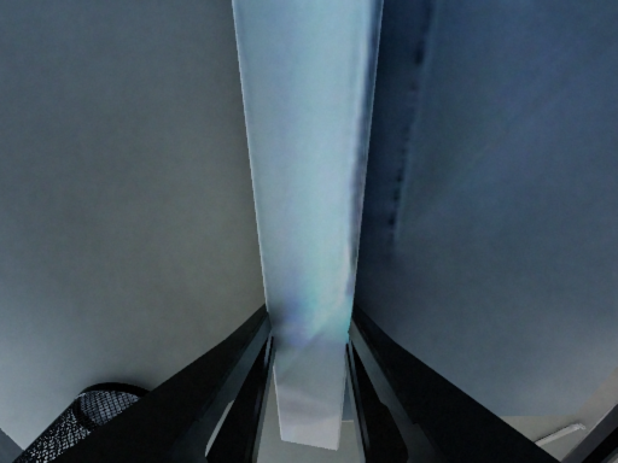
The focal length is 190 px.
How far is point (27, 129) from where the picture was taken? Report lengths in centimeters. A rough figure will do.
Somewhere near 9 centimeters.

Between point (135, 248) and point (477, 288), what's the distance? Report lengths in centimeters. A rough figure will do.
Around 19 centimeters.

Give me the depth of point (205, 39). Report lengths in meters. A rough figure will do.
I'd estimate 0.08 meters.

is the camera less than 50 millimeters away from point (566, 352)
no

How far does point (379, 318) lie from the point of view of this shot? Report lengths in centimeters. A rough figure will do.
About 10 centimeters.

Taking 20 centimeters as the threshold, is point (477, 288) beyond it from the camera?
no

